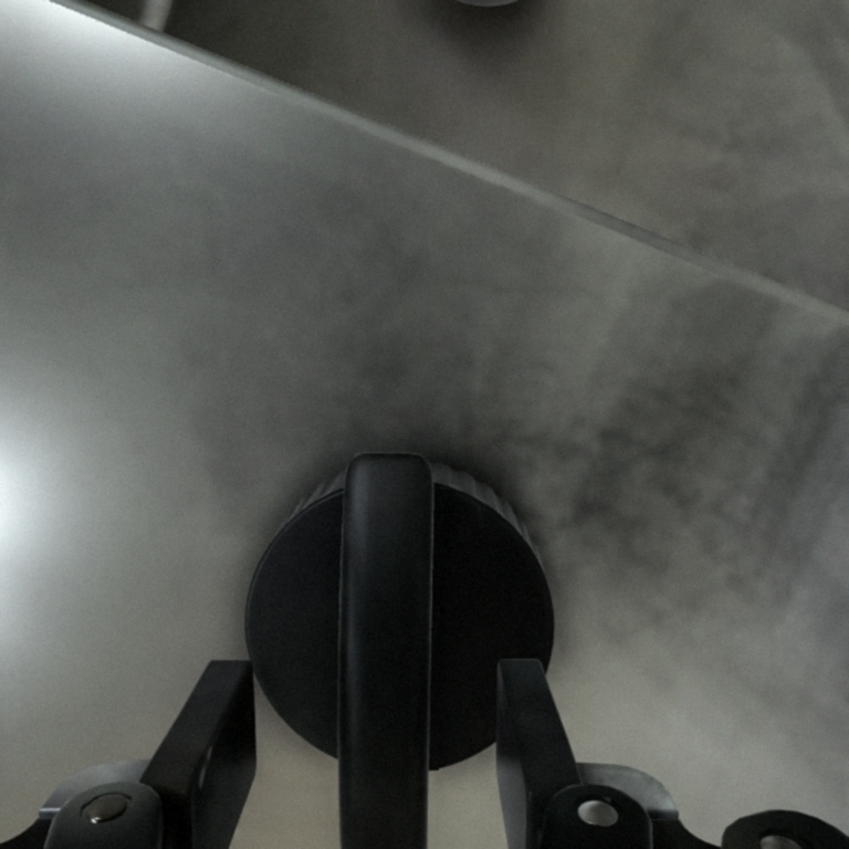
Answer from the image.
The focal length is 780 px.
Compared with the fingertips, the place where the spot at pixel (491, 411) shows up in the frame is higher.
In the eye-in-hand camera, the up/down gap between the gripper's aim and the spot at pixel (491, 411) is 4.5cm up.
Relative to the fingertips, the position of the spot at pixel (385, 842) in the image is lower.
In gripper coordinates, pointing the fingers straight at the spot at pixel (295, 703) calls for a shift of 2.1cm left and 1.7cm down.
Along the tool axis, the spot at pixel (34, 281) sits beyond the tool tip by 5.8cm.
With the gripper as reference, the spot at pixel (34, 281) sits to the left.
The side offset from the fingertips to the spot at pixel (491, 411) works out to 2.4cm right.
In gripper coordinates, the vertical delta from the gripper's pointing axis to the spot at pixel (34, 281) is 7.5cm up.
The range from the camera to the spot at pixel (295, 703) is 17.4cm.
